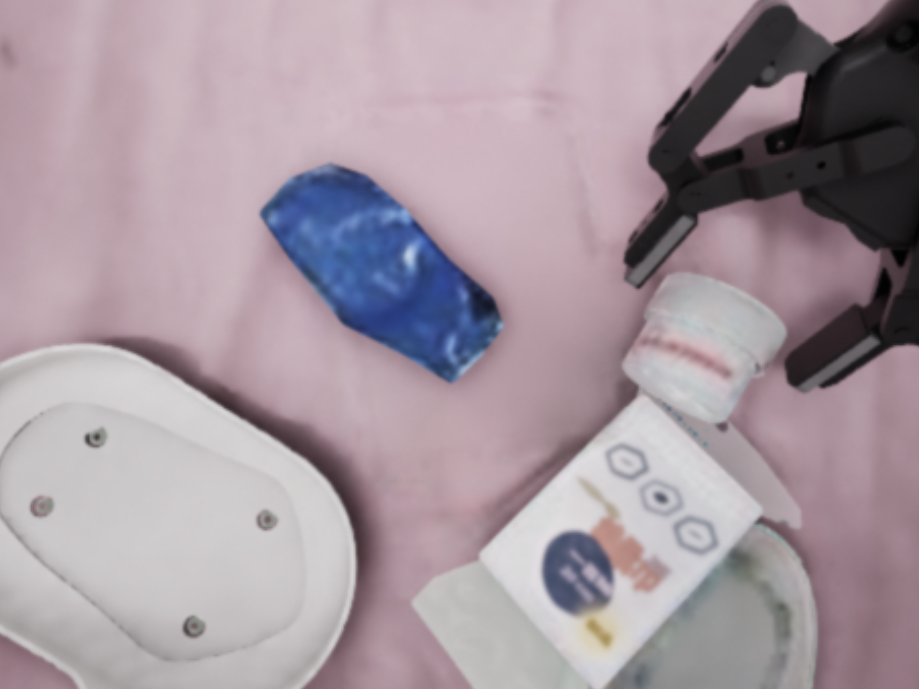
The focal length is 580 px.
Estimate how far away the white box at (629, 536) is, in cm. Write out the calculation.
True span ≈ 16.0 cm
Edges: (468, 680), (742, 436)
Span in pixels = √((742 − 468)² + (680 − 436)²) = 367 px
Distance = focal length × true span ÷ span in pixels = 580 × 16.0 ÷ 367 = 25.3 cm
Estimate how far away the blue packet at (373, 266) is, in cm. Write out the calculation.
True span ≈ 11.3 cm
Edges: (286, 179), (471, 363)
Span in pixels = √((471 − 286)² + (363 − 179)²) = 261 px
Distance = focal length × true span ÷ span in pixels = 580 × 11.3 ÷ 261 = 25.1 cm
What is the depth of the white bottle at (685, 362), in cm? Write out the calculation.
True span ≈ 4.6 cm
Edges: (639, 335), (740, 395)
Span in pixels = √((740 − 639)² + (395 − 335)²) = 117 px
Distance = focal length × true span ÷ span in pixels = 580 × 4.6 ÷ 117 = 22.8 cm
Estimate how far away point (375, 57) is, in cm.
28.0
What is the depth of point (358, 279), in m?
0.244
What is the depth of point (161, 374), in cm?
22.6
